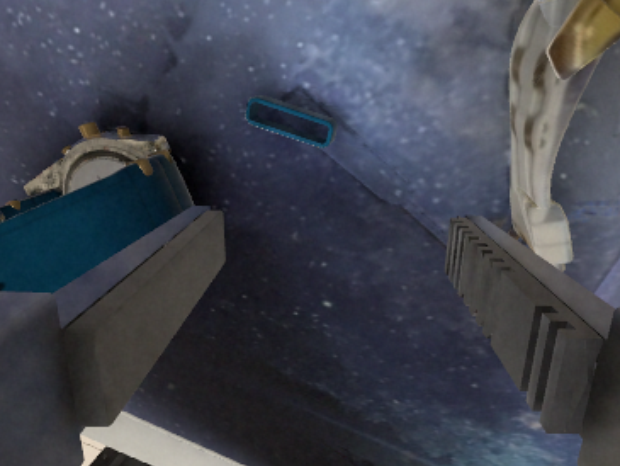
Check if the spot at (48,84) is closer to camera than the spot at (612,254).
No.

From where the camera is, is the spot at (70,172) the more distant one compared to the spot at (196,410)?
No.

Estimate the distance from the camera to the spot at (422,402).
It's 19.8 cm away.

Quick one: depth of the spot at (73,60)?
18.3 cm.

Give me the range from the camera to the spot at (411,364).
The camera is 19.2 cm from the spot at (411,364).

